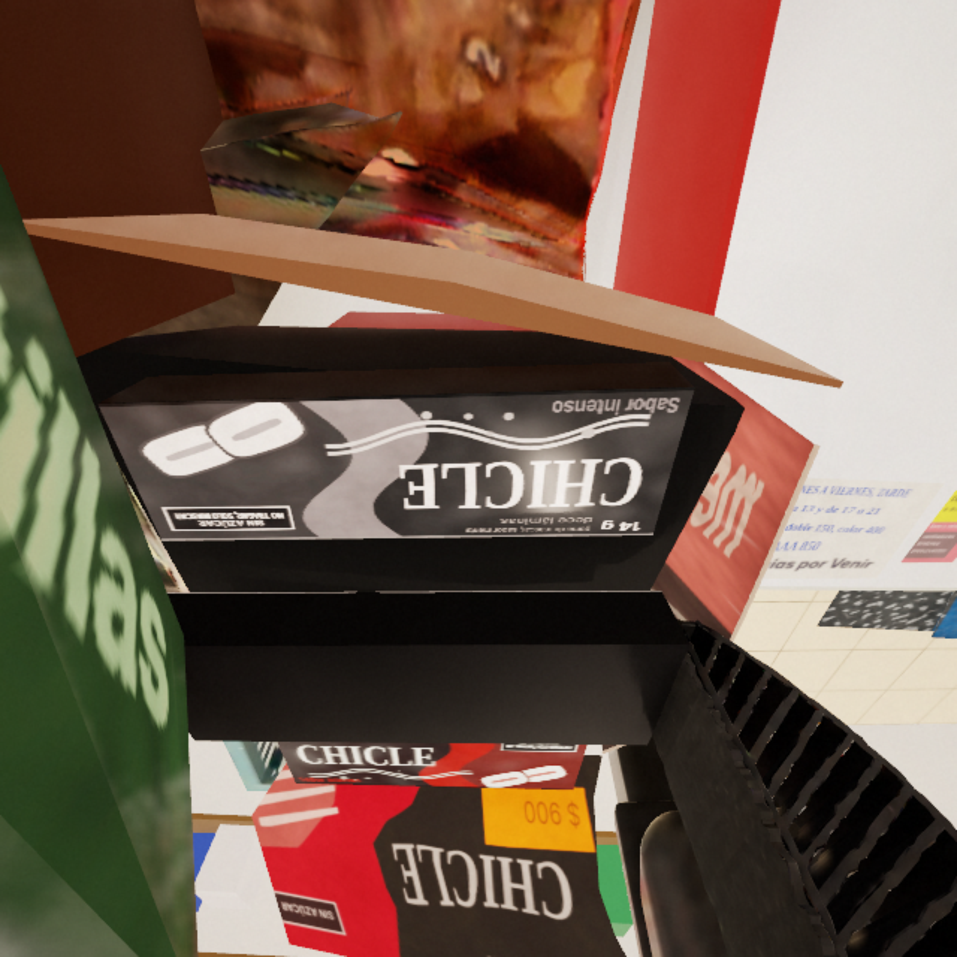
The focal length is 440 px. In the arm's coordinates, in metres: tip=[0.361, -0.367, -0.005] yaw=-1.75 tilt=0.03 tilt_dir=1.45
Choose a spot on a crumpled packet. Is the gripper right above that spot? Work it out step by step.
Crumpled packet: pixel (293, 154)
Spot straight below the gripper: (428, 572)
Offset right in the picture ≈ -0.027 m
Offset up in the picture ≈ 0.087 m
Picture right, in the arm's axes = (cos(yaw), sin(yaw)) = (cos(-1.75), sin(-1.75)) = (-0.178, -0.984)
Picture up, in the arm's axes = (-sin(yaw), cos(yaw)) = (0.984, -0.178)
Move = offset right × picture right + offset up × picture up = -0.027 × (-0.178, -0.984) + 0.087 × (0.984, -0.178) = (0.090, 0.011) m
Goal = tip + move = (0.361, -0.367) + (0.090, 0.011) = (0.451, -0.356) m
Distance to move = √(0.090² + 0.011²) = 0.091 m
Lined up (within 0.02 m)? 0.091 ≥ 0.02, so no
